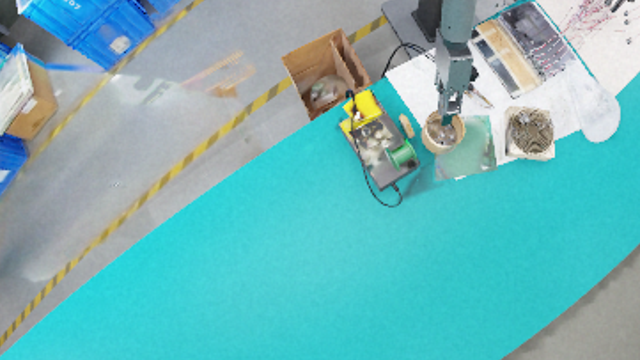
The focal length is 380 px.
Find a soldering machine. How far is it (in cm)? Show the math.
Pixel: (369, 116)
Edge pixels: (349, 99), (400, 178)
Size in the image = √((400 - 349)² + (178 - 99)²) = 94 px
True size ≈ 20.1 cm
Depth = focal length · true size / size in the image = 380 · 20.1 / 94 = 81.3 cm
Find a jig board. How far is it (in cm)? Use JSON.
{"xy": [502, 34], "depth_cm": 84.5}
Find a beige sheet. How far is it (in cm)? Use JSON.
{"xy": [555, 0], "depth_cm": 85.6}
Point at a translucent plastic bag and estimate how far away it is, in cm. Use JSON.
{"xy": [593, 110], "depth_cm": 80.8}
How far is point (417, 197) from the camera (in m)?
0.83
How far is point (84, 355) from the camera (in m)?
0.85
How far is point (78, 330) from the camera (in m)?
0.86
